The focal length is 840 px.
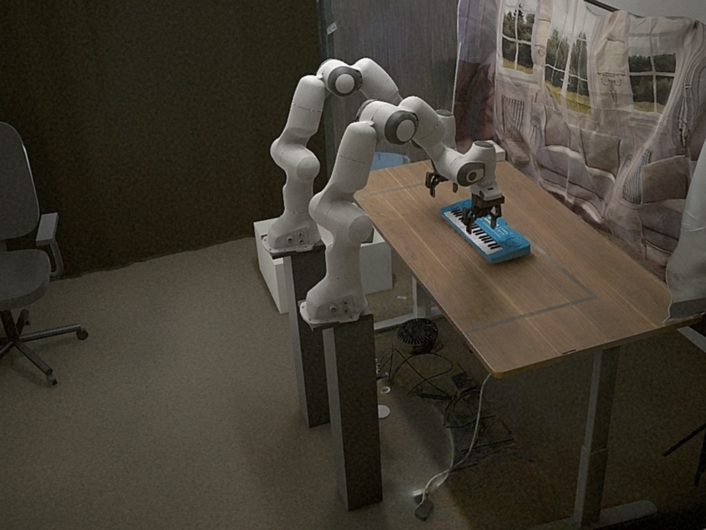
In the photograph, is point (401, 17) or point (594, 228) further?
point (401, 17)

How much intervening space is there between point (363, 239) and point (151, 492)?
149.2cm

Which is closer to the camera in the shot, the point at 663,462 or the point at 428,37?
the point at 663,462

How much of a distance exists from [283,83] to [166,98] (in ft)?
2.13

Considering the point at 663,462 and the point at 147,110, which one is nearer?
the point at 663,462

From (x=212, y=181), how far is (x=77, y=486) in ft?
6.53

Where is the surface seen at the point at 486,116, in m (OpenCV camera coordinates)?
(0.612, -0.679, 3.850)

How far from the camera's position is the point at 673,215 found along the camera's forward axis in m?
2.73

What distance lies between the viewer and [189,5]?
428.7cm

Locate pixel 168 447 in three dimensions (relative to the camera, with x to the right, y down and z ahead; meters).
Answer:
(-0.776, 0.767, 3.529)

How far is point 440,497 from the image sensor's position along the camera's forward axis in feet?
10.53

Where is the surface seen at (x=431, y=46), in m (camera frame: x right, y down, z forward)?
(0.459, -1.281, 4.926)

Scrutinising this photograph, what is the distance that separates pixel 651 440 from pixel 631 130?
132.7 cm

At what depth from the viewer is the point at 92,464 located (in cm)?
346.5

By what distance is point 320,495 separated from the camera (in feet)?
10.66

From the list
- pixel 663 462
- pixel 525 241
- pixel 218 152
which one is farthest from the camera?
pixel 218 152

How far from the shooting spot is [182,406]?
3749 millimetres

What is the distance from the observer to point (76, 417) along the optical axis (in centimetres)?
372.9

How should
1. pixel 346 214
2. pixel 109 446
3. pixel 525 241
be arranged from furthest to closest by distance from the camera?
pixel 109 446, pixel 525 241, pixel 346 214

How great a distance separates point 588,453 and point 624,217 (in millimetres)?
814

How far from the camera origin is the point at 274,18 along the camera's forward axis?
447.3cm

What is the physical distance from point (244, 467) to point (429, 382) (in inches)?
33.87

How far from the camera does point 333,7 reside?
4610 millimetres
